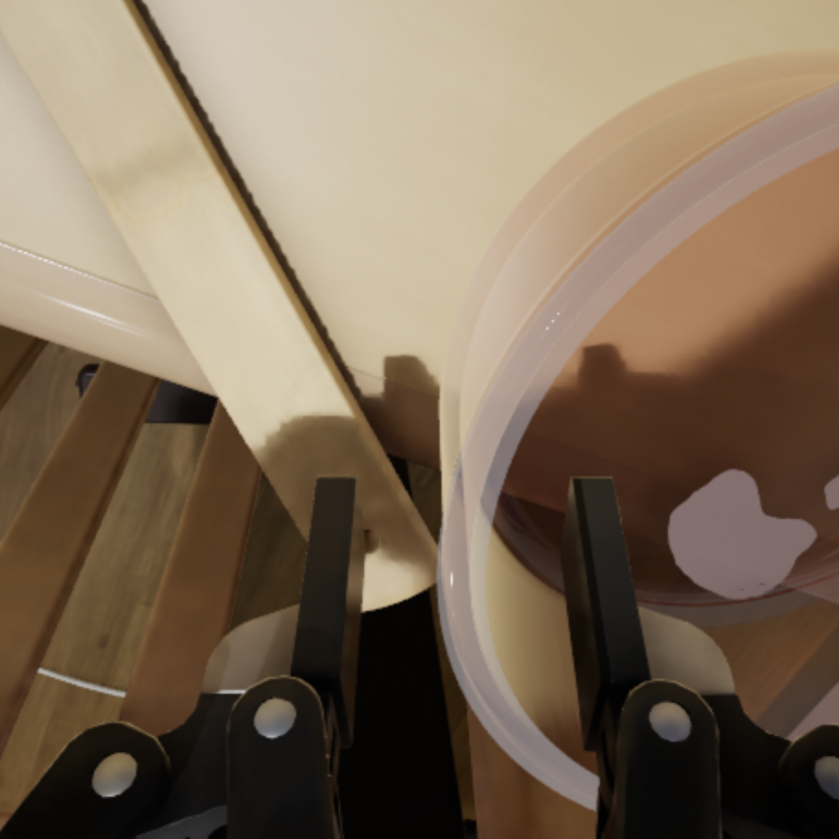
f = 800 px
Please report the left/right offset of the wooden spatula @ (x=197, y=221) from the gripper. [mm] left by 50 millimeters
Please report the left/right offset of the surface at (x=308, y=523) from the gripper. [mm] left by 35 millimeters
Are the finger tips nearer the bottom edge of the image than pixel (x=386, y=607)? no
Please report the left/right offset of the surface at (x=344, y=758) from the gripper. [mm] left by 67 millimeters
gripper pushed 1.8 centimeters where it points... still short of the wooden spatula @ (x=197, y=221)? yes
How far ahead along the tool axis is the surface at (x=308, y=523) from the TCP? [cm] 2.5 centimeters
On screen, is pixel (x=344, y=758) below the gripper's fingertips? yes
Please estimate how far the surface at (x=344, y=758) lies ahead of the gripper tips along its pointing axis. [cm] 12.5 centimeters
